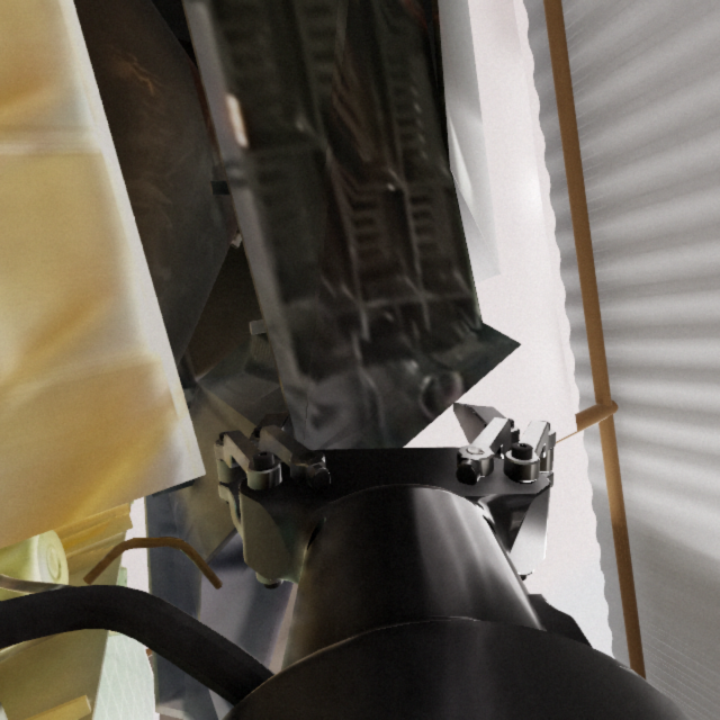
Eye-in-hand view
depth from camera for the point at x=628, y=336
Somewhere near 1.54 metres.
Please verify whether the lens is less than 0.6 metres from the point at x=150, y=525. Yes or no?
Yes.
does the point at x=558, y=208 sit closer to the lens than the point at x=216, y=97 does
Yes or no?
No.
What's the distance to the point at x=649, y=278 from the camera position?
Around 1.44 metres.
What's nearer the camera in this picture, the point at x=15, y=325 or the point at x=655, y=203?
The point at x=15, y=325 is the nearer one.
